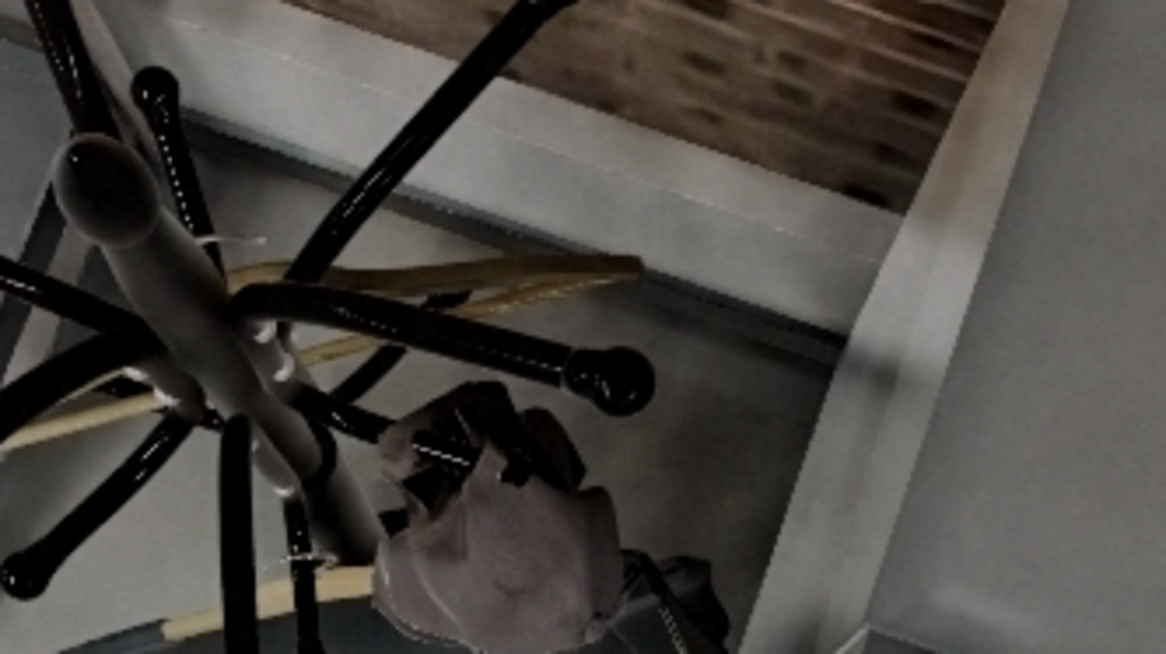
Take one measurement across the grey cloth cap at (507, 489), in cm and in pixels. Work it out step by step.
Real span ≈ 13.6 cm
Opposite edges: (507, 385), (507, 653)
Apparent span = 653 − 385 = 268 px
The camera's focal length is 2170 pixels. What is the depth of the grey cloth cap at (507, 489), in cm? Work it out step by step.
Depth = focal length × real span ÷ apparent span = 2170 × 13.6 ÷ 268 = 110.1 cm
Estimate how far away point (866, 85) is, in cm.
179.4
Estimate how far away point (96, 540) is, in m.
2.356
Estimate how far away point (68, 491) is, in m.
2.363
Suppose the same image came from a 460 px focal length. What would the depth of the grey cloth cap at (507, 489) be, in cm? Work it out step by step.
Depth = focal length × real span ÷ apparent span = 460 × 13.6 ÷ 268 = 23.3 cm
